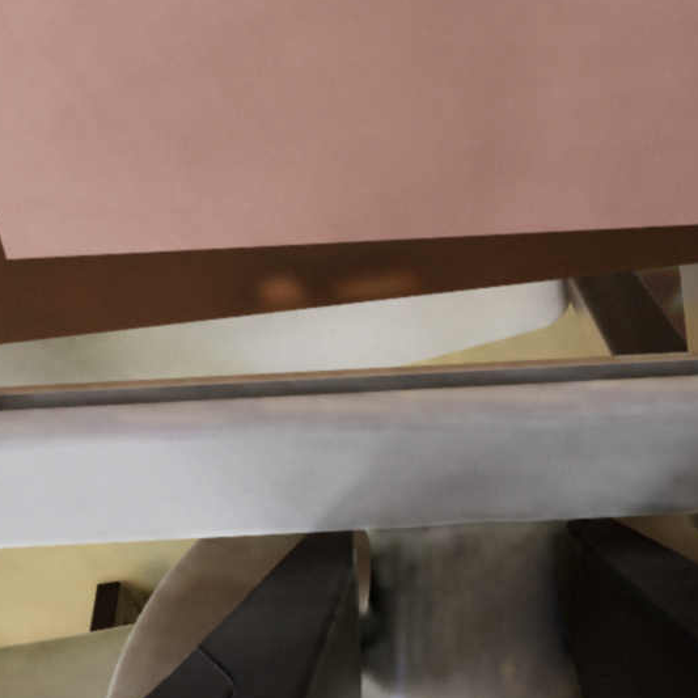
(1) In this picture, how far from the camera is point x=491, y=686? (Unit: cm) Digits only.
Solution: 9.6
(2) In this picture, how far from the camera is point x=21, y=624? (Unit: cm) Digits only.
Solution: 144.6
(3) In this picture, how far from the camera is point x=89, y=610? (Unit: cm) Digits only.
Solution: 142.7
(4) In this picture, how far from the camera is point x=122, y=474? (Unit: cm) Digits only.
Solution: 8.2
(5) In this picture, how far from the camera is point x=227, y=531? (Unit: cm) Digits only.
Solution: 8.7
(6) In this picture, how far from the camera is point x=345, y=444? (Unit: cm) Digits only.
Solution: 8.0
